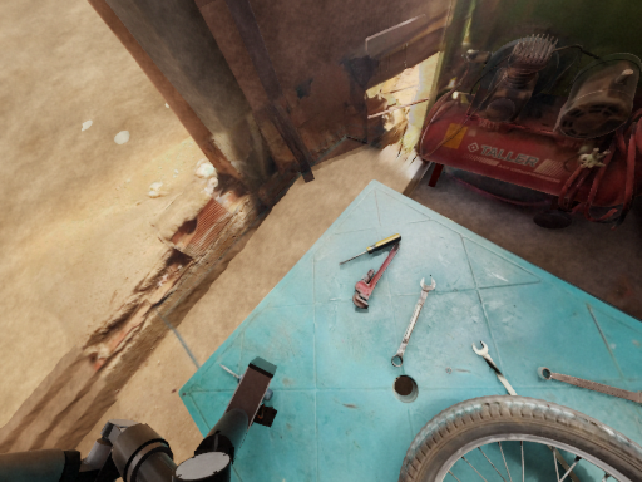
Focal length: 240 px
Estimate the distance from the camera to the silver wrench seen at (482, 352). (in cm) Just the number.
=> 47.8
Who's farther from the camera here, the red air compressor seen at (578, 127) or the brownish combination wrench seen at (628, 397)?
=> red air compressor
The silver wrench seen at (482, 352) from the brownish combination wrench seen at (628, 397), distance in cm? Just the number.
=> 22.8
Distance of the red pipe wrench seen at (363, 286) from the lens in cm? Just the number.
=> 55.9
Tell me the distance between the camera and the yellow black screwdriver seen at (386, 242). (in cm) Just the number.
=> 58.4
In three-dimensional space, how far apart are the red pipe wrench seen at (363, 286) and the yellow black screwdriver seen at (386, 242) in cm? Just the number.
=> 12.4
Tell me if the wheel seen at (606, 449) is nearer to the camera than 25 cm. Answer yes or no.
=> No.
